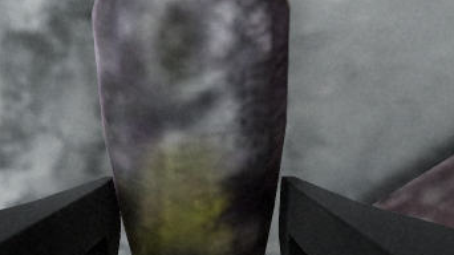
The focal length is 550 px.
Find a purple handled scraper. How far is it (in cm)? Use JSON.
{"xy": [190, 83], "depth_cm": 9.0}
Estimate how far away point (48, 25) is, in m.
0.14
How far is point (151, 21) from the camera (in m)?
0.09
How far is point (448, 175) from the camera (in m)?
0.15
